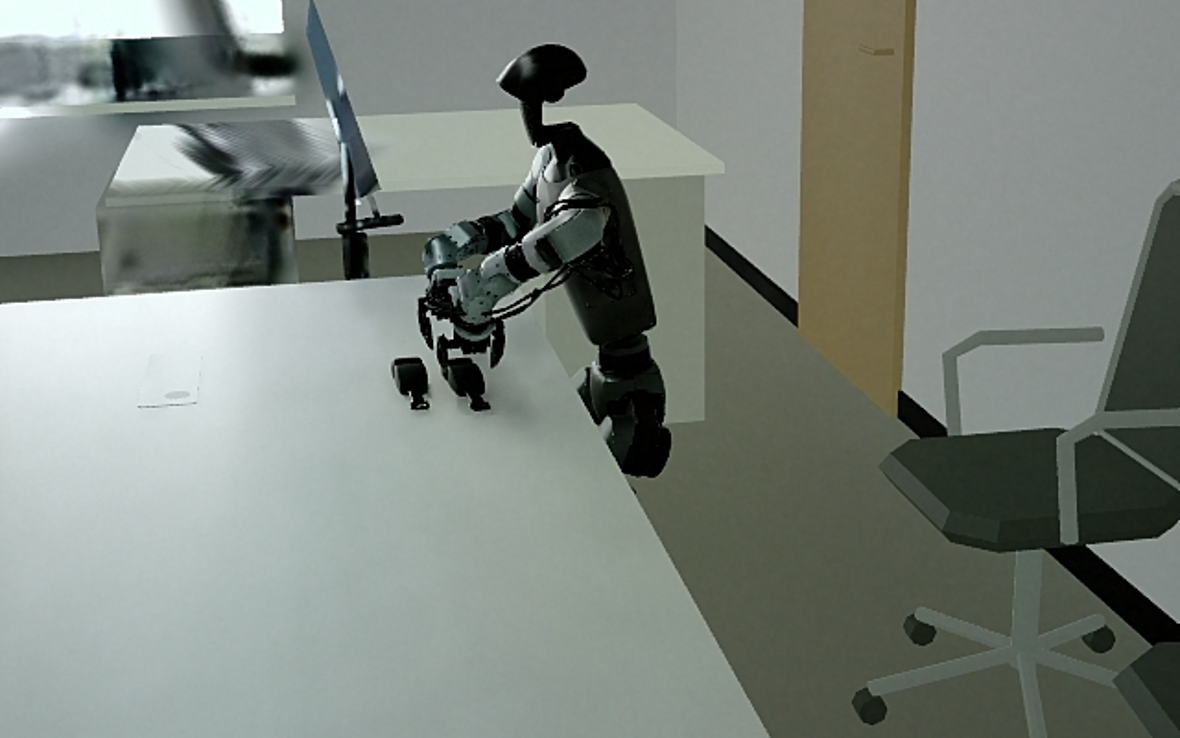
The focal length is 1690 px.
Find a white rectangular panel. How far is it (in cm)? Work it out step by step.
Position in the image: (170, 379)
Edges: (143, 379), (198, 379)
Apparent size = 198 - 143 = 55 px
Actual size ≈ 9.2 cm
Distance from the camera = focal length × actual size / apparent size = 1690 × 9.2 / 55 = 282.7 cm
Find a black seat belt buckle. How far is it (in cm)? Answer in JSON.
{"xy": [461, 386], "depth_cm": 265.3}
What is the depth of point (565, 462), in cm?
237.2
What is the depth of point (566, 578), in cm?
199.4
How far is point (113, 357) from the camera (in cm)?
291.6
